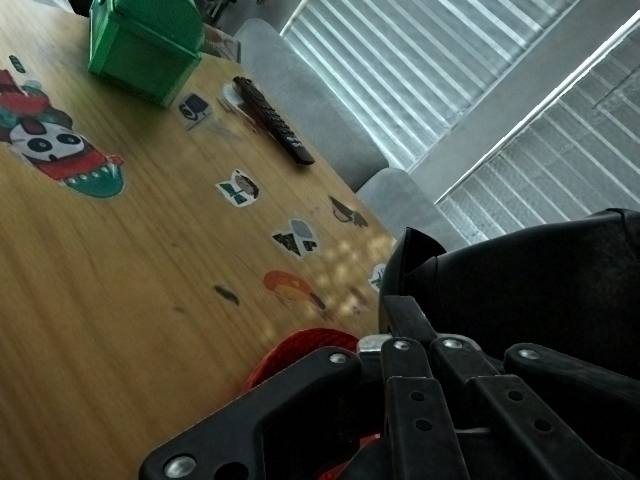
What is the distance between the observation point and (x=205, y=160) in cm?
42.3

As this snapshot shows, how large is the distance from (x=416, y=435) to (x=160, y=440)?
0.591ft

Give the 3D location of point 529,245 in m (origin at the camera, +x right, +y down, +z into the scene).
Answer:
(0.082, 0.002, 0.173)

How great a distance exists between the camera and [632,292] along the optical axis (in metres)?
0.142

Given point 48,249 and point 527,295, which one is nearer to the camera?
point 527,295

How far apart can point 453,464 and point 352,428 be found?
0.149 ft

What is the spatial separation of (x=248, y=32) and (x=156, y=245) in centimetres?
172.8

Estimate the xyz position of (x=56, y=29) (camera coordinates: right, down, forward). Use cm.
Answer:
(-24.5, -19.6, 41.0)

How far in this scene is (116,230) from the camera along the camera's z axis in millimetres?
290

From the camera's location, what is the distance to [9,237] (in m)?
0.238

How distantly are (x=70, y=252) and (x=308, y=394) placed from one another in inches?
8.39

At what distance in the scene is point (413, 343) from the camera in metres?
0.120

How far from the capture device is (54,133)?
0.314m

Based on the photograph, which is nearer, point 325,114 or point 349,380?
point 349,380

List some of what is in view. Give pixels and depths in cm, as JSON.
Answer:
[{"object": "black remote control", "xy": [295, 147], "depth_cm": 55.7}, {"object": "green container", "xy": [121, 35], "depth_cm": 38.0}]

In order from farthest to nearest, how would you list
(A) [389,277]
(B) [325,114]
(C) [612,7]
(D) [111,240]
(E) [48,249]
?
(B) [325,114]
(C) [612,7]
(D) [111,240]
(E) [48,249]
(A) [389,277]

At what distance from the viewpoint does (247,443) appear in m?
0.083

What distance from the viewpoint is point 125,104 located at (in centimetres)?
39.9
